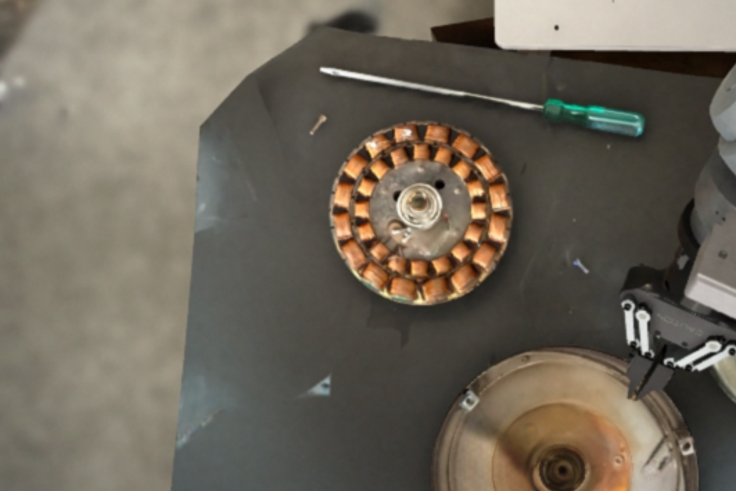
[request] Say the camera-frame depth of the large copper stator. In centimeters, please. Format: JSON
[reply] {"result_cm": 116.5}
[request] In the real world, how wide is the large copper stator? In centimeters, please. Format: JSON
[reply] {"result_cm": 14.6}
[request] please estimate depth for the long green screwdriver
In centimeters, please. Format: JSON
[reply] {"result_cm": 119.2}
